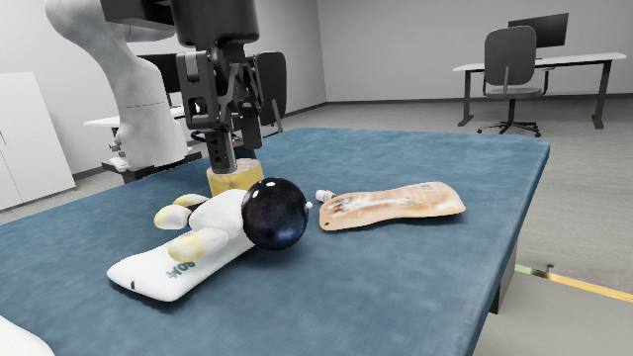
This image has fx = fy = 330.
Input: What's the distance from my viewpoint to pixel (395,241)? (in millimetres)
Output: 375 mm
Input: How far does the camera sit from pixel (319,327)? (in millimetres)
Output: 266 mm
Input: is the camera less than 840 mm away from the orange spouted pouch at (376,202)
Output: Yes
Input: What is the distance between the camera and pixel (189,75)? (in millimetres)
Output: 254 mm
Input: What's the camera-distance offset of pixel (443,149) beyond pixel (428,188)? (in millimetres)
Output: 234 mm
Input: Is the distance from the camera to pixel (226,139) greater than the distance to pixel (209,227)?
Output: No
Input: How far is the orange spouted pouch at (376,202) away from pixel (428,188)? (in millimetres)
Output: 82 mm
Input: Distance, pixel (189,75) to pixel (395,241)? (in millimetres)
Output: 270 mm
